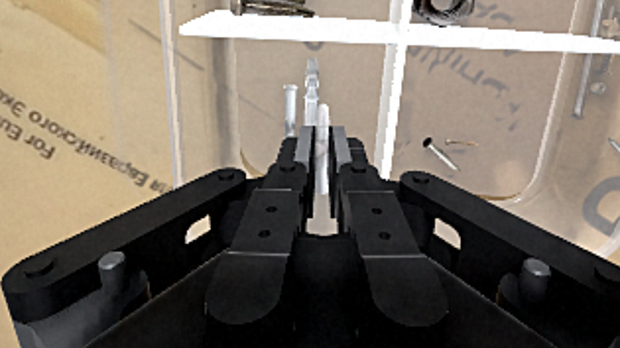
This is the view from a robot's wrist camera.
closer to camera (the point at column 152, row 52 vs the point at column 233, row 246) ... the point at column 233, row 246
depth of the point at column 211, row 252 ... 11.4 cm
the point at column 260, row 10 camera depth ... 15.7 cm
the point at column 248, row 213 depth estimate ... 8.7 cm
